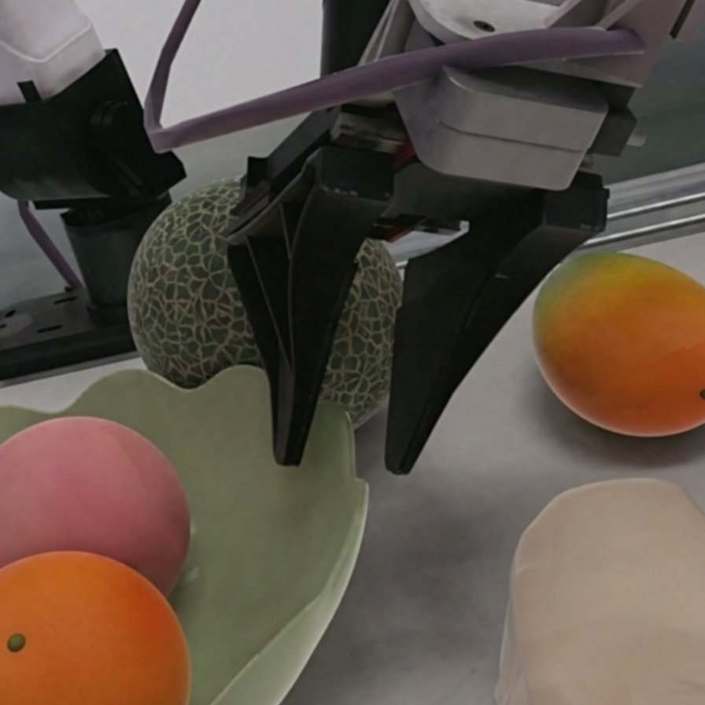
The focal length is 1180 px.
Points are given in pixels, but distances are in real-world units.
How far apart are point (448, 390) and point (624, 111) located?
126mm

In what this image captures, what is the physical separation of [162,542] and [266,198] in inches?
4.76

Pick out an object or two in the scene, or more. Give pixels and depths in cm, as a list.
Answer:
- oval fake produce (677, 362): 42.1 cm

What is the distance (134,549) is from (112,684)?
0.071 metres

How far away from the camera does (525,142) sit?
0.918 ft

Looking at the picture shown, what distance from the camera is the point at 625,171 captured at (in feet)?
2.348

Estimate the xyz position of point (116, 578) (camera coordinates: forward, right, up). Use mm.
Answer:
(342, -68, -65)

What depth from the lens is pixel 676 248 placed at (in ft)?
1.989

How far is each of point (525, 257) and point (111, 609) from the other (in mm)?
158

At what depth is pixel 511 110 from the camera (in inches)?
10.70

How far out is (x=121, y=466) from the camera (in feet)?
1.289

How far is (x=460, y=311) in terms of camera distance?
37.6cm

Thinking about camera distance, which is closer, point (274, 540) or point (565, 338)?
point (274, 540)

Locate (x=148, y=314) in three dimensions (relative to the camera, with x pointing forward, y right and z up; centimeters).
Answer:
(46.9, -8.1, 1.5)

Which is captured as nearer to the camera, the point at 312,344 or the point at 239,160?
the point at 312,344

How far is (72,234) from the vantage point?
0.649m

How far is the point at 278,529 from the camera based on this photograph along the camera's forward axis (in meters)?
0.419
